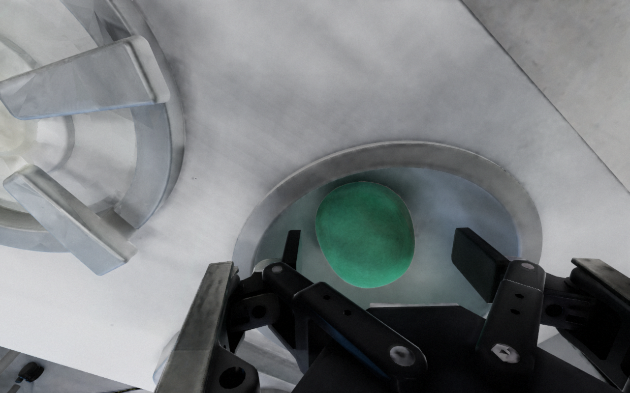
Left or right of the claw is the point at [323, 193]? left
The point at [454, 209] is to the right of the end effector, true? (yes/no) yes
Horizontally speaking, is the point at [313, 275] right of the tool tip? (yes/no) no
Along the direction of approach, how far does the point at [313, 275] lie ahead of the tips? No need to be exact. about 0.03 m
How far forward until the jaws are level with the point at [323, 193]? No need to be exact. about 0.02 m
